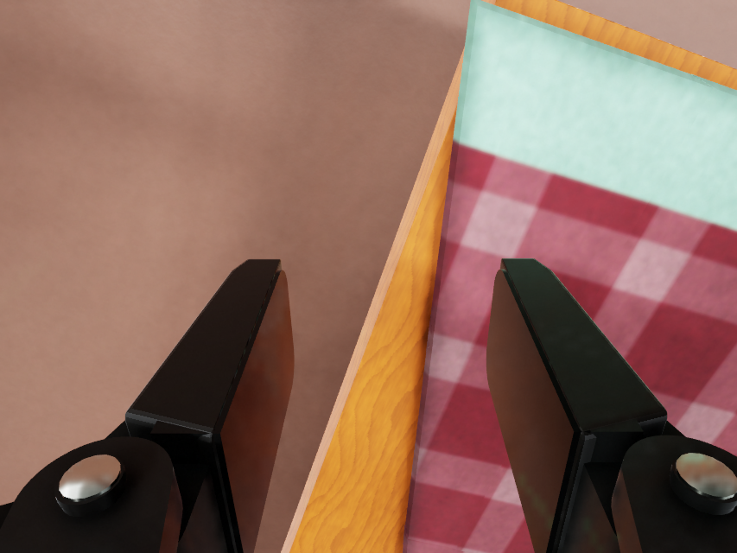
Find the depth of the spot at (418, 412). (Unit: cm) 15.9 cm
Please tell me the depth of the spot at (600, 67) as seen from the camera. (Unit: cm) 10.9 cm
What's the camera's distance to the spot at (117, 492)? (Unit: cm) 4.2 cm
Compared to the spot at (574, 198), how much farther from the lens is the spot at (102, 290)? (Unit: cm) 13.1 cm
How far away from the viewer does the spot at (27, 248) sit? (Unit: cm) 24.4 cm
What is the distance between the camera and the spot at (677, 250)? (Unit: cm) 12.7 cm
